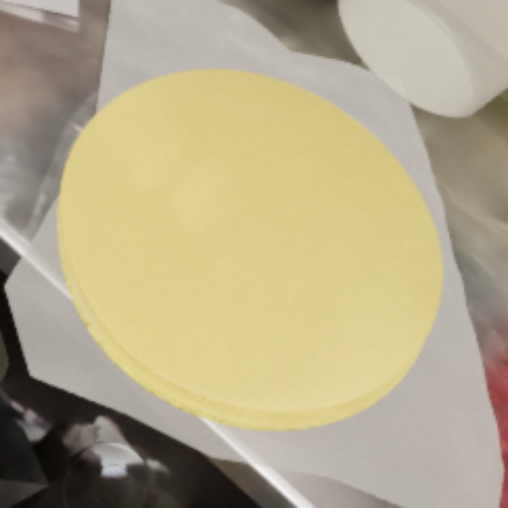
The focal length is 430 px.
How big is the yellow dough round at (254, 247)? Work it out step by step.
Physical size ≈ 14.8 cm
Opposite edges: (109, 102), (388, 381)
Size in pixels = √((388 − 109)² + (381 − 102)²) = 395 px
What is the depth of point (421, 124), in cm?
25.0
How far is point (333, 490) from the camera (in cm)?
14.9
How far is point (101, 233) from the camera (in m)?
0.14
